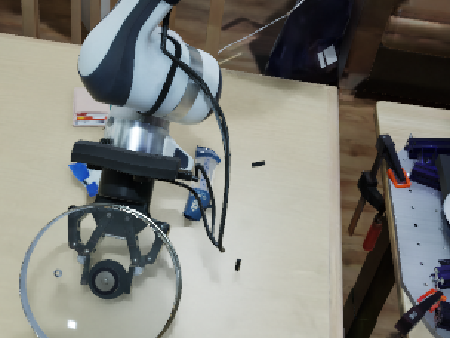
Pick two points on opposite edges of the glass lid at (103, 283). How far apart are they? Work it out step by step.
Actual size ≈ 21.1 cm
Opposite edges: (19, 283), (181, 283)
Size in the image = 181 - 19 = 162 px
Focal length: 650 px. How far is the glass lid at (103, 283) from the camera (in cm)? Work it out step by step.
Depth = focal length × actual size / size in the image = 650 × 21.1 / 162 = 84.7 cm
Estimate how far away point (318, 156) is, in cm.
117.8
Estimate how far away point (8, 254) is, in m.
0.954
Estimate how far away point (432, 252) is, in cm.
100.9
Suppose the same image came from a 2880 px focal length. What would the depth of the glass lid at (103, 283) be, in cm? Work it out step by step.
Depth = focal length × actual size / size in the image = 2880 × 21.1 / 162 = 375.1 cm
